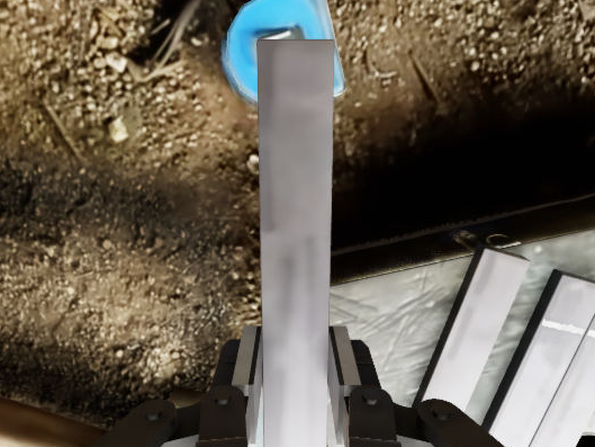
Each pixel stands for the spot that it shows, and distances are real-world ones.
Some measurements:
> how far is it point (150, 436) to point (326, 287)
~74 mm
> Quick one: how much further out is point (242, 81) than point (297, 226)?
~96 mm
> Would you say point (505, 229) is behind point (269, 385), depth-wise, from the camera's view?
yes
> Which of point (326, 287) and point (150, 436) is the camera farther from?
point (326, 287)
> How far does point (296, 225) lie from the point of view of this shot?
~156 mm
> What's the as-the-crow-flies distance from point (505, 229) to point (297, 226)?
~159 mm
